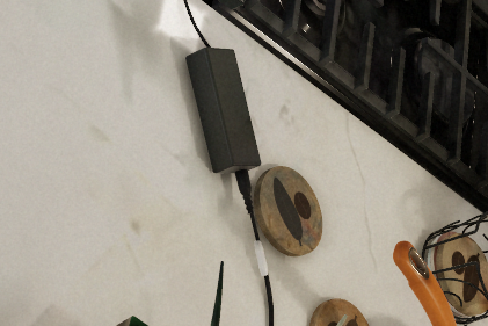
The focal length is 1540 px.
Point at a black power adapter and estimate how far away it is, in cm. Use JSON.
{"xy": [234, 133], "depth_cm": 155.6}
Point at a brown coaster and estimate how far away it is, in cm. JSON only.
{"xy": [289, 221], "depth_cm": 161.6}
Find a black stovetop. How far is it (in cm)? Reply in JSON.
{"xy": [463, 40], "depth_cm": 193.7}
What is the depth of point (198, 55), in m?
1.57
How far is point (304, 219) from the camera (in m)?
1.64
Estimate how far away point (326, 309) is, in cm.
162.0
